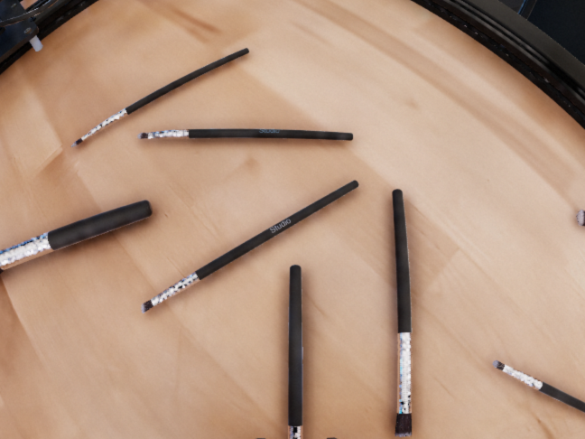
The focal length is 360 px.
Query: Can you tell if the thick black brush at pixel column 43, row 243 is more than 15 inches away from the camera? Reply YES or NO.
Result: NO
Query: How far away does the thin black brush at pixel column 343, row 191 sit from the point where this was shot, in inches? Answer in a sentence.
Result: Measured from the camera, the thin black brush at pixel column 343, row 191 is 8.0 inches away.
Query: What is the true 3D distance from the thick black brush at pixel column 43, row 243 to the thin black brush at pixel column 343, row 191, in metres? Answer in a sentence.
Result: Measured point to point, the thick black brush at pixel column 43, row 243 and the thin black brush at pixel column 343, row 191 are 0.188 metres apart.
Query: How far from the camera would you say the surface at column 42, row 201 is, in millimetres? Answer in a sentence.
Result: The z-distance from the camera to the surface at column 42, row 201 is 212 millimetres.
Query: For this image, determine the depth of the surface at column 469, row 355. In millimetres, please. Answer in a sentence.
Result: The distance from the camera to the surface at column 469, row 355 is 169 millimetres.
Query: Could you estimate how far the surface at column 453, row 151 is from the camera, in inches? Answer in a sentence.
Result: Measured from the camera, the surface at column 453, row 151 is 8.6 inches away.
